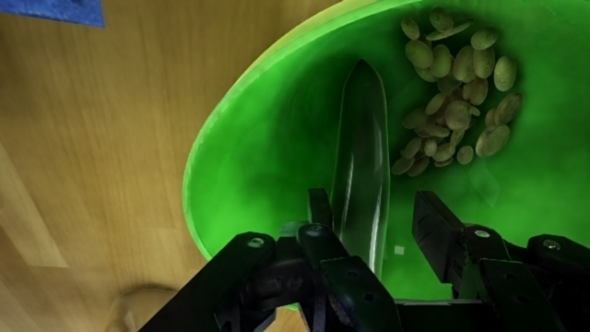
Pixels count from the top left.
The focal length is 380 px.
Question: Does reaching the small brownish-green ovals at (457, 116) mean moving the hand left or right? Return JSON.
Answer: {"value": "right"}

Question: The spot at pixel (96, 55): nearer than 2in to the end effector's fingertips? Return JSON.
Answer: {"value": false}

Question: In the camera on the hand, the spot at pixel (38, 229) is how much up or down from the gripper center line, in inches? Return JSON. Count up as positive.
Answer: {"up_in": -2}

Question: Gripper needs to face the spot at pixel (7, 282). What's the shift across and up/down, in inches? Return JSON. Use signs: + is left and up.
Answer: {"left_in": 10, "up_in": -4}

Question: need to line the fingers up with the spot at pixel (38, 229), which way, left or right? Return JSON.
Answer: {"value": "left"}

